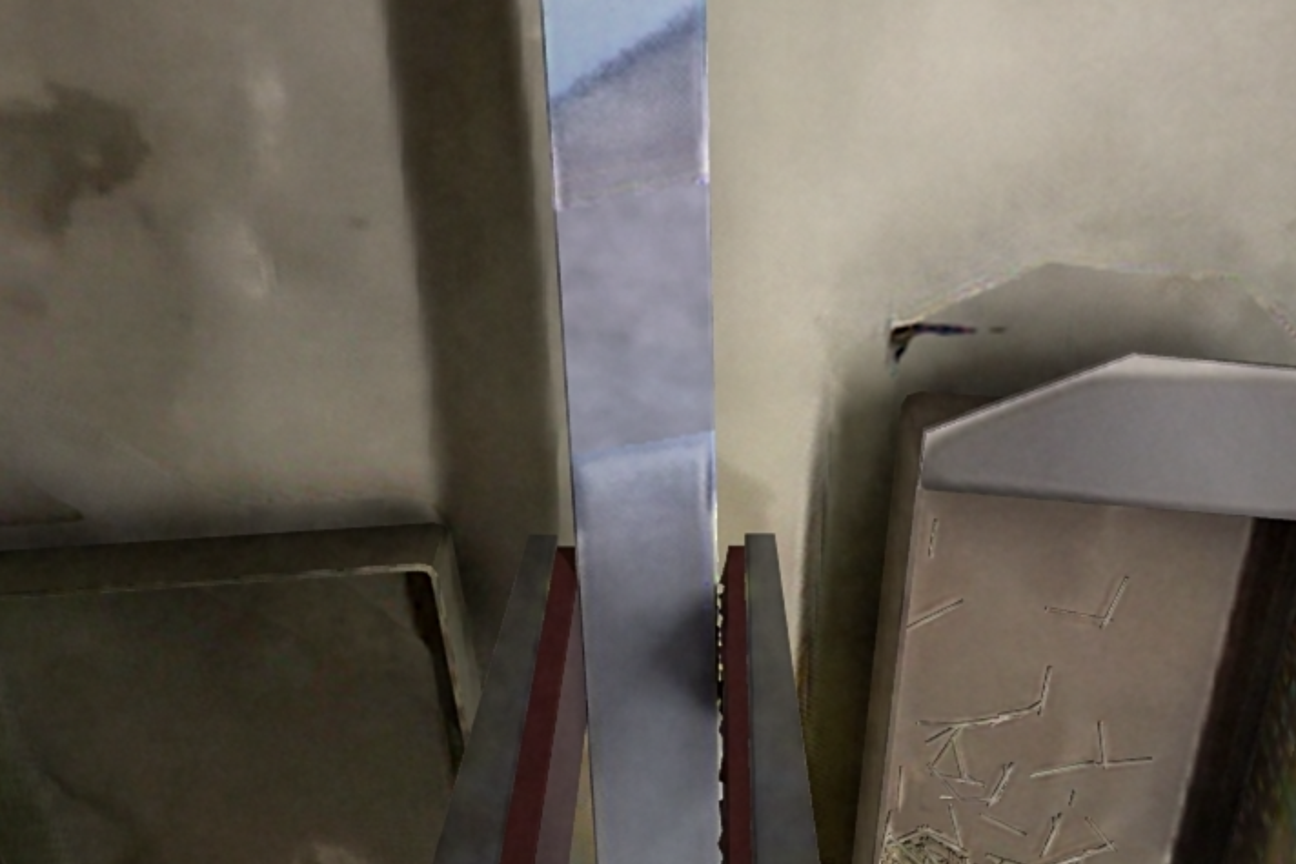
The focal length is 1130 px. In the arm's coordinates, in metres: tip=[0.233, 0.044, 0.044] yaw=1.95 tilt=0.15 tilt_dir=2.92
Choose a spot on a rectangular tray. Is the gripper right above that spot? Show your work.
Rectangular tray: pixel (1164, 690)
Spot straight below the gripper: (646, 445)
Gap right in the picture: about 0.083 m
Gap up in the picture: about -0.044 m
Picture right, in the arm's axes = (cos(yaw), sin(yaw)) = (cos(1.95), sin(1.95)) = (-0.370, 0.929)
Picture up, in the arm's axes = (-sin(yaw), cos(yaw)) = (-0.929, -0.370)
Move = gap right * picture right + gap up * picture up = 0.083 * (-0.370, 0.929) + (-0.044) * (-0.929, -0.370) = (0.010, 0.093) m
Goal = tip + move = (0.233, 0.044) + (0.010, 0.093) = (0.243, 0.137) m
Distance to move = sqrt(0.010^2 + 0.093^2) = 0.094 m
Lined up (within 0.02 m)? 0.094 >= 0.02, so no
